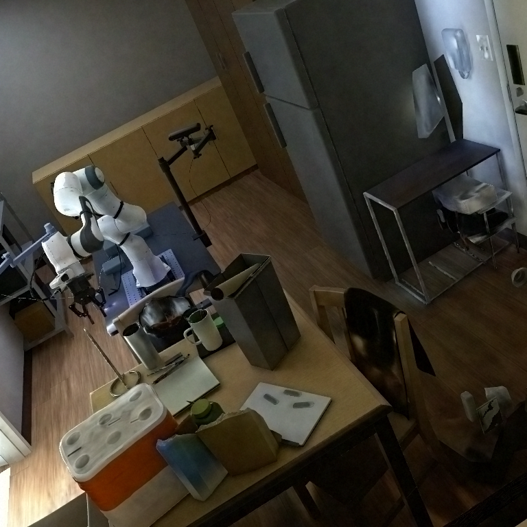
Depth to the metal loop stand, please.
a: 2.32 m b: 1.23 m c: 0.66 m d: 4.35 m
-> a
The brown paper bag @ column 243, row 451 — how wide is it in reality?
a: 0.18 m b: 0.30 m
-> a
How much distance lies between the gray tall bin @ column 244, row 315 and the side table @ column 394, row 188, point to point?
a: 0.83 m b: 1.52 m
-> b
